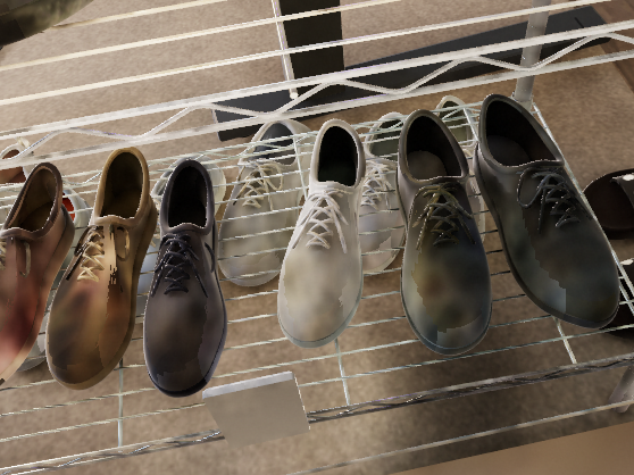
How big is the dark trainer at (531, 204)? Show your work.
Real size: about 27.7 cm
Endpoints: (480, 108), (597, 328)
Size in the image = sqrt((597 - 480)^2 + (328 - 108)^2) = 249 px
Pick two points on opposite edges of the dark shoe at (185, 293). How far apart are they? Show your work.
Real size: about 27.0 cm
Endpoints: (185, 160), (185, 396)
Size in the image = 396 - 160 = 236 px
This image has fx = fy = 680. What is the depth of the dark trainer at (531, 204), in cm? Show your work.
Distance from the camera = focal length * real size / size in the image = 680 * 27.7 / 249 = 75.6 cm
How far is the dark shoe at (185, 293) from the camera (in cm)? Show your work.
Distance from the camera = focal length * real size / size in the image = 680 * 27.0 / 236 = 77.8 cm
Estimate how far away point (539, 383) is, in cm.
85.1
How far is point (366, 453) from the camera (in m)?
0.821
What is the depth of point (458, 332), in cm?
69.4
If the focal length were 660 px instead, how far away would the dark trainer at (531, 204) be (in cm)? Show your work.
Distance from the camera = focal length * real size / size in the image = 660 * 27.7 / 249 = 73.4 cm
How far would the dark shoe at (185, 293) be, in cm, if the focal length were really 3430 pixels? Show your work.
Distance from the camera = focal length * real size / size in the image = 3430 * 27.0 / 236 = 392.4 cm
